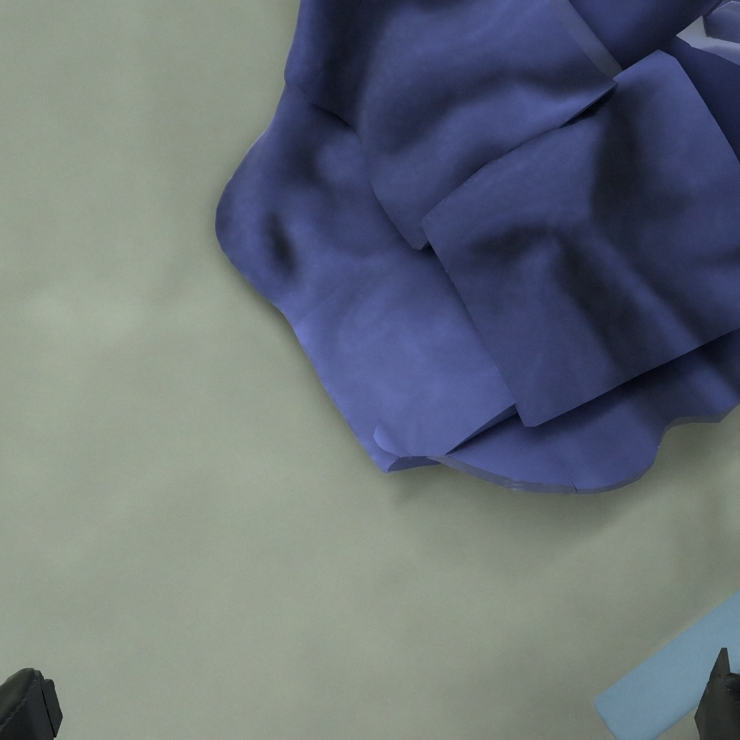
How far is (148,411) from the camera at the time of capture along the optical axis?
242 millimetres

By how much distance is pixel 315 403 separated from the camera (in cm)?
24.5

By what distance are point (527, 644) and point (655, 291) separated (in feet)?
0.476

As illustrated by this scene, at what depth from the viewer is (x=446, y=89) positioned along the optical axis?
16.1cm

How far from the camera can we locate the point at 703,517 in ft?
0.807

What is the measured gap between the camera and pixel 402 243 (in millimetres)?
199

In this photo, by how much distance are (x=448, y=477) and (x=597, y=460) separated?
7.1cm

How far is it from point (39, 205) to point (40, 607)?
5.82 inches

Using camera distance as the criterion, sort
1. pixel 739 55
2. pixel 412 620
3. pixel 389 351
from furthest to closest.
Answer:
pixel 412 620 → pixel 389 351 → pixel 739 55

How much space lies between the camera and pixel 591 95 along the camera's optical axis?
5.70 inches

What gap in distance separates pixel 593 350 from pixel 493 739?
15.5cm

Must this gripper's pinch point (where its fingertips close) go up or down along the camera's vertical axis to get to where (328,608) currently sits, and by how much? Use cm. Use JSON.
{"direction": "down", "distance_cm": 3.9}

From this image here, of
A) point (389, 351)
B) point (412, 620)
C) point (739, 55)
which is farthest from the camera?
point (412, 620)

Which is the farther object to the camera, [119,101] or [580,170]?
[119,101]

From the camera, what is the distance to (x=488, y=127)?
0.153 m

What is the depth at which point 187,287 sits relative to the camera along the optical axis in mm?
247

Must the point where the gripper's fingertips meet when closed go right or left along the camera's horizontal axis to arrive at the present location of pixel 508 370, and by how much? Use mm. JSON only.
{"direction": "right", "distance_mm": 35}

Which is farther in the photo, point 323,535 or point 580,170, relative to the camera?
point 323,535

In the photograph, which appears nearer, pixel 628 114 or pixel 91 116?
pixel 628 114

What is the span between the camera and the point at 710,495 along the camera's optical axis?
9.71 inches

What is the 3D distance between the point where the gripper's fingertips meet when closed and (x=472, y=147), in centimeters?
12.2

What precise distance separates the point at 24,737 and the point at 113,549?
0.161 m

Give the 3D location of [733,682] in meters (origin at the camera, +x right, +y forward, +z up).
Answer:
(0.049, 0.088, -0.042)

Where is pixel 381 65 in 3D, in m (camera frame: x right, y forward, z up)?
(0.003, 0.177, 0.082)

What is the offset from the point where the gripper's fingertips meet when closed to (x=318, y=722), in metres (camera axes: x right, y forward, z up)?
(-0.020, 0.141, -0.079)

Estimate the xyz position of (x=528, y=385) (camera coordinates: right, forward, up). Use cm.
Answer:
(4.1, 17.0, -0.4)

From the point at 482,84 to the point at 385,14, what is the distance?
0.040m
